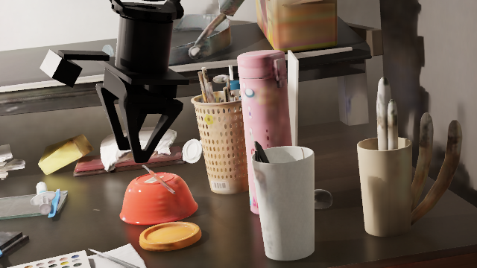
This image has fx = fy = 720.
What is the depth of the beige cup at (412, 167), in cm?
88.6
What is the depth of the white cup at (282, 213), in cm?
84.6
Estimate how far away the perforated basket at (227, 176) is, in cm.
109.8
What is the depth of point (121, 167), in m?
1.280
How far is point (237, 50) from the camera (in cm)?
127.5
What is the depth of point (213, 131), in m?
1.068
